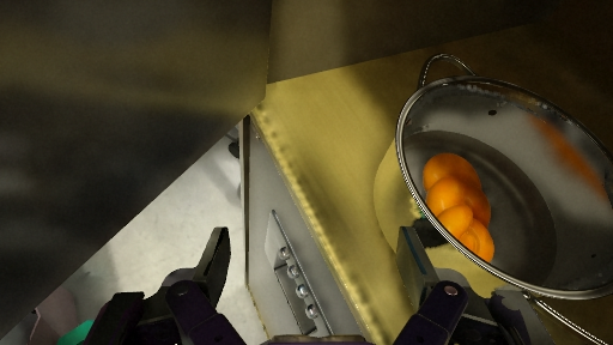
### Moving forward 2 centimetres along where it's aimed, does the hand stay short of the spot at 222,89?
yes

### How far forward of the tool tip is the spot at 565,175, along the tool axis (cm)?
Roughly 3 centimetres.

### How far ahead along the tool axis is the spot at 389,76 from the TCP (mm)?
The spot at 389,76 is 142 millimetres ahead.

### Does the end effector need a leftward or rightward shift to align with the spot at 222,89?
My answer: left.

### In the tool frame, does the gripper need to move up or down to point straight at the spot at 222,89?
You'd move up.

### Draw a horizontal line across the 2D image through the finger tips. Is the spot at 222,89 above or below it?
In the 2D image, the spot at 222,89 is above the finger tips.

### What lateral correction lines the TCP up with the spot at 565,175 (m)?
About 0.16 metres right, I think.

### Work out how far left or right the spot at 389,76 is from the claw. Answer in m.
0.07 metres right, roughly.

